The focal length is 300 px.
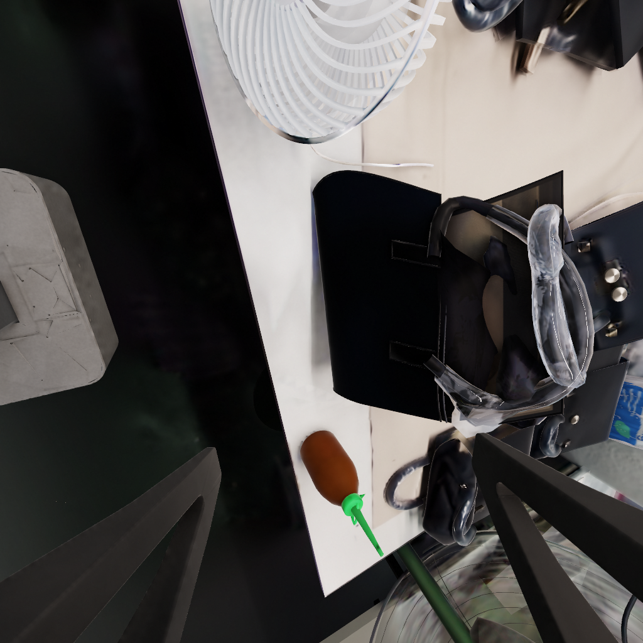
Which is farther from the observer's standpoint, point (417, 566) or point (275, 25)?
point (417, 566)

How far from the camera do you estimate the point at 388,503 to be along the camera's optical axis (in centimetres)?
57.8

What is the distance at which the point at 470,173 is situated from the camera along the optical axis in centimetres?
43.3

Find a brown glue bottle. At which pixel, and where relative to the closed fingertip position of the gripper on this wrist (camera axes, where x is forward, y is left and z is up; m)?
(335, 475), offset (0.286, -0.011, -0.153)

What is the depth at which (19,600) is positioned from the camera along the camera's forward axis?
47 mm

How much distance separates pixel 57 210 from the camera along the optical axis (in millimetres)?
691

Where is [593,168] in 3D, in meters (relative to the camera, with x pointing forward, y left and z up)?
(0.537, -0.485, 0.273)

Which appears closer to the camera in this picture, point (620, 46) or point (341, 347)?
point (341, 347)

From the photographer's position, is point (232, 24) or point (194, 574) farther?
point (232, 24)

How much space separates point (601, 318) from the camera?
505mm

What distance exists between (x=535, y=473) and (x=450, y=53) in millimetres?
479

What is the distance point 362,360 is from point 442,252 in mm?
137

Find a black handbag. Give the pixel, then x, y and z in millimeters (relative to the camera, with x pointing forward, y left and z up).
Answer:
(435,273), at (291, -110, 46)

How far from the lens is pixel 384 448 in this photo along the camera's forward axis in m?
0.541

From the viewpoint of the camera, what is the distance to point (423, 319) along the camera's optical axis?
0.951ft

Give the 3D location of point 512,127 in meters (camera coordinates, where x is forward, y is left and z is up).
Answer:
(0.438, -0.277, 0.281)

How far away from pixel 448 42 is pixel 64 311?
0.886 meters

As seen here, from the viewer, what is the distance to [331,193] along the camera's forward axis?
327 millimetres

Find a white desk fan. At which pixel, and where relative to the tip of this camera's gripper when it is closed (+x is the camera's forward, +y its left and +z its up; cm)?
(308,61), offset (7.1, 1.5, 19.8)

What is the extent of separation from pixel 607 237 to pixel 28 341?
119.2cm
